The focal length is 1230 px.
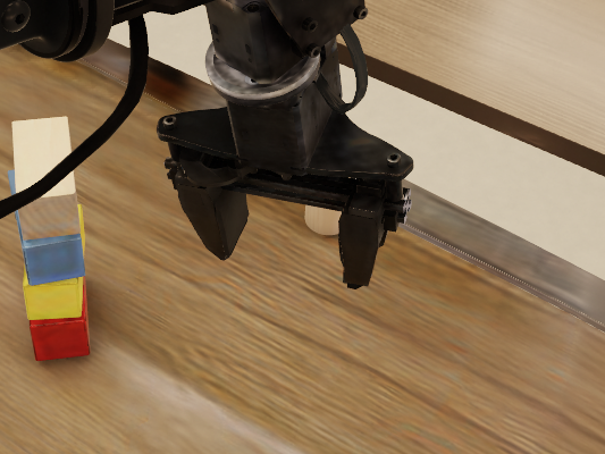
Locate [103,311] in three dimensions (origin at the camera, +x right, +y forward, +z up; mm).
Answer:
(-116, 716, -49)

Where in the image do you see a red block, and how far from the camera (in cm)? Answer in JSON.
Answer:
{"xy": [59, 338], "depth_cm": 67.7}

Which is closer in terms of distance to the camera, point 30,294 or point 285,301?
point 30,294

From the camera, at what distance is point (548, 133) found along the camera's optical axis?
2.115ft

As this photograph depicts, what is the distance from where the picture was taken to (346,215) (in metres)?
0.47

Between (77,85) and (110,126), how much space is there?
50.0 centimetres

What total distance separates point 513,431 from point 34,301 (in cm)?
26.8

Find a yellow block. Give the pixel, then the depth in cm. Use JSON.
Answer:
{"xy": [61, 300], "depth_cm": 65.9}

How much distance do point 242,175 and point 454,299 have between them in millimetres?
292

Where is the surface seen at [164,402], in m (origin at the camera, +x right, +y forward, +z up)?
(-0.076, 0.673, -0.096)

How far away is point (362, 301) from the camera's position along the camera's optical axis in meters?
0.73

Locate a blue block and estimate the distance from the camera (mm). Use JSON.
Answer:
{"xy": [39, 259], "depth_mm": 635}

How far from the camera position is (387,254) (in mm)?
758

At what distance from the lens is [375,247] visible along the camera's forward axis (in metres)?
0.48

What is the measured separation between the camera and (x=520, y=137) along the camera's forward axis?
0.66 m

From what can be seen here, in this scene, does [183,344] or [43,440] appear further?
[183,344]

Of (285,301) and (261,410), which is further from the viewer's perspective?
(285,301)

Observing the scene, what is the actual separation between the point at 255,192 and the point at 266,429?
0.21 meters

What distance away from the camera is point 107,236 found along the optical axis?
29.84 inches

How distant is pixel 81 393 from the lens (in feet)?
2.21
